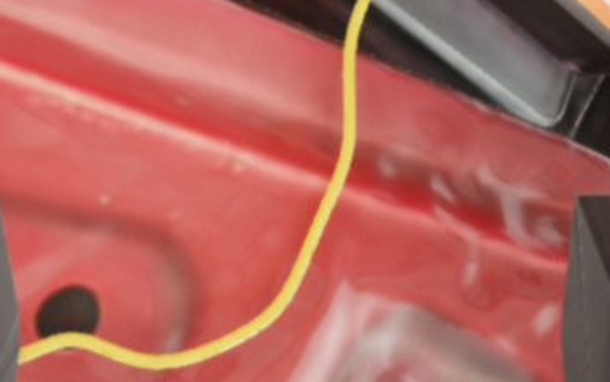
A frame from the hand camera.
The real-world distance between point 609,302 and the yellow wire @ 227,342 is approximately 18.3 centimetres.
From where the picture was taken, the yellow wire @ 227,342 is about 27.5 centimetres away.
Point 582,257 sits 10.7 centimetres from the camera.
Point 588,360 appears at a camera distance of 10.5 centimetres.
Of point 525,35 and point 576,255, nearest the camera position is point 576,255.
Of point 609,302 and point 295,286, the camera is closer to point 609,302.
